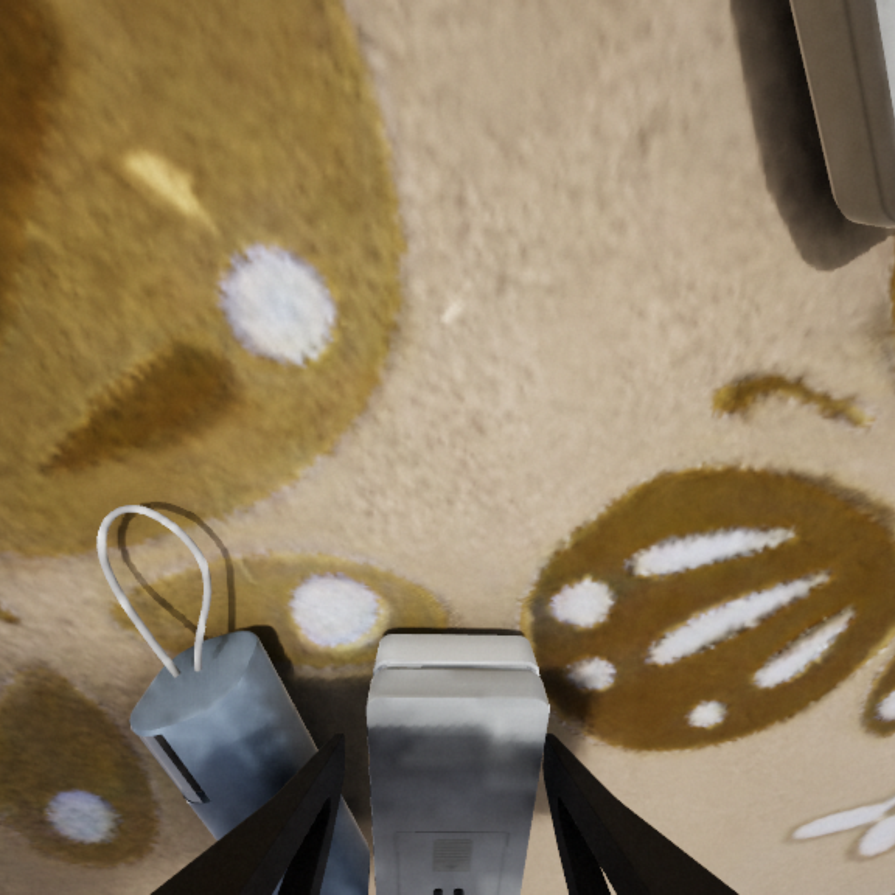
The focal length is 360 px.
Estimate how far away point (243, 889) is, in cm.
6.1
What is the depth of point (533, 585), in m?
0.110
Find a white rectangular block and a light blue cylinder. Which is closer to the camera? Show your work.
White rectangular block: pixel (463, 832), depth ≈ 11.1 cm
Light blue cylinder: pixel (201, 735), depth ≈ 8.7 cm
Depths: 8.7 < 11.1
Closer: light blue cylinder
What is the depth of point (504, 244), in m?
0.077
